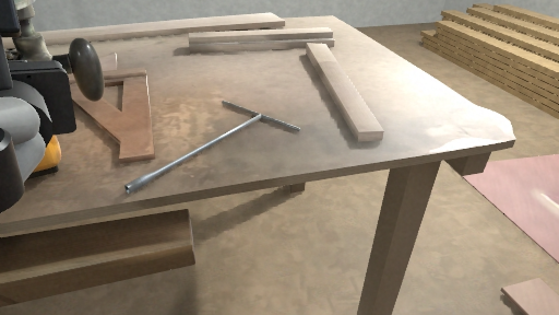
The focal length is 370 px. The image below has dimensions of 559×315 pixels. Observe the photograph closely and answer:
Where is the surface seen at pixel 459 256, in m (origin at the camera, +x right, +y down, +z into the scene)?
(0.702, 0.386, 1.444)

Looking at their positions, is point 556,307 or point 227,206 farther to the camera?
point 227,206

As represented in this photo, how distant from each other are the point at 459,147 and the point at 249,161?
37.4 centimetres

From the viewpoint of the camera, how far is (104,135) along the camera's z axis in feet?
2.19

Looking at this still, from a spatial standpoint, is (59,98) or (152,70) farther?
(152,70)

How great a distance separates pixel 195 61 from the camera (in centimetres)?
98.3

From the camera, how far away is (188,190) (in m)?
0.54

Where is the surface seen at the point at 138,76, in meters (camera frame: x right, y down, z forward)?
(-0.330, -0.190, 0.864)

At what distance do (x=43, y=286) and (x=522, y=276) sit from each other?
1.52 m

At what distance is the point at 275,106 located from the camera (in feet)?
2.54

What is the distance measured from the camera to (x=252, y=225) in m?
1.57

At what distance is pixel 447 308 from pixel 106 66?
1287 millimetres

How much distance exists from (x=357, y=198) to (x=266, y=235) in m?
0.48

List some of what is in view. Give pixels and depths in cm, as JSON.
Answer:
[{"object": "thick wooden board", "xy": [363, 115], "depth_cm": 70.4}, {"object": "long wooden plank", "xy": [114, 30], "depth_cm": 116.4}, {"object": "grooved wooden beam", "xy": [195, 46], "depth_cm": 102.5}]

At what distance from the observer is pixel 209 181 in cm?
56.1

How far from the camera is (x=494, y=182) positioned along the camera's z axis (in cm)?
182.1

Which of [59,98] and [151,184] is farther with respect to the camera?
[151,184]

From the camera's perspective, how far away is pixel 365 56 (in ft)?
3.46
